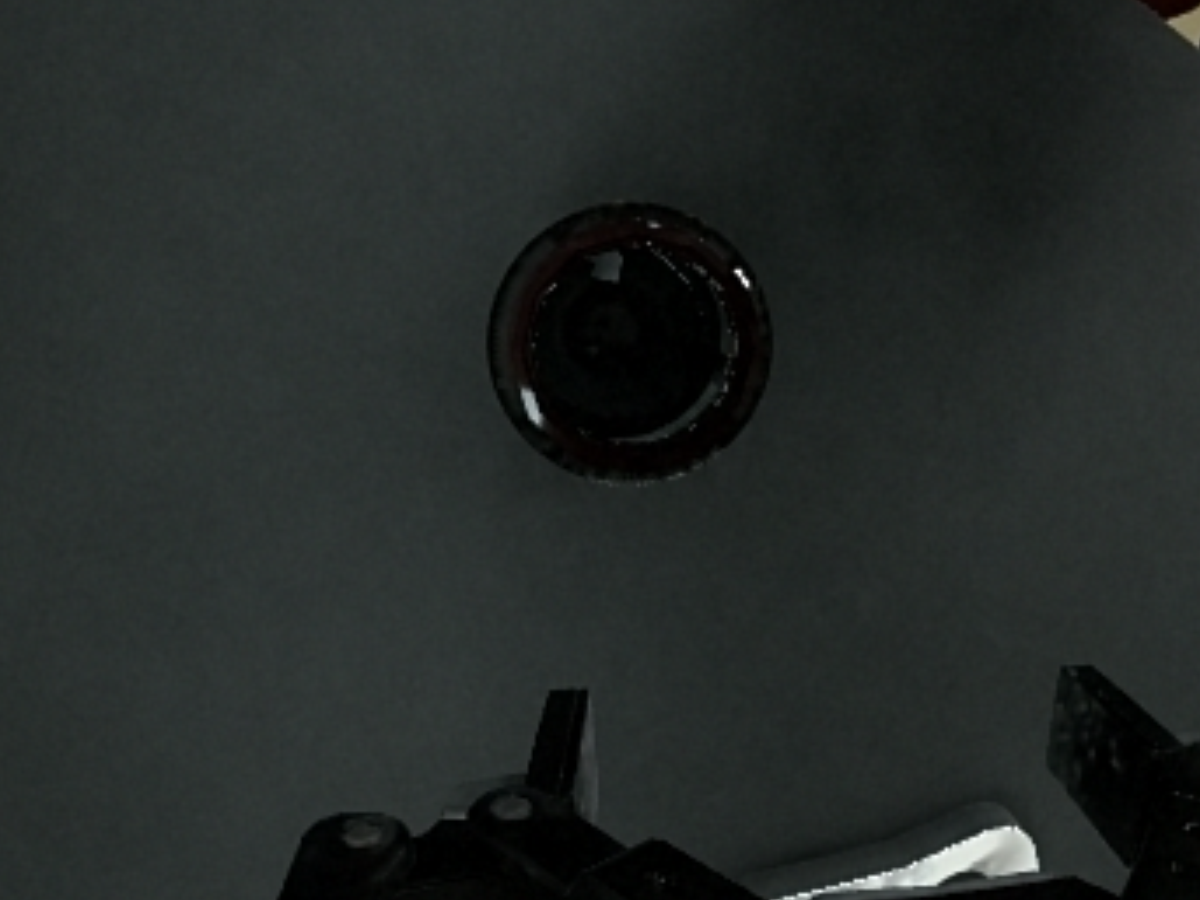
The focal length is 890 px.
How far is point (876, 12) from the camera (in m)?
0.245
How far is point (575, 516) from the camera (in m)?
0.290
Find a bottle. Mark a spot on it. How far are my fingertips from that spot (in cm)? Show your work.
Where the fingertips would meet: at (816, 701), depth: about 16.7 cm
Bottle: at (613, 386), depth: about 27.7 cm
Forward = object depth - fingertip depth = 27.7 - 16.7 = 11.0 cm
Right of the fingertips: about -4.2 cm
Down from the fingertips: about -8.4 cm
Distance = sqrt(forward^2 + right^2 + down^2) = sqrt(11.0^2 + (-4.2)^2 + (-8.4)^2) = 14.5 cm
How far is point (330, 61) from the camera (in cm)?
24.0
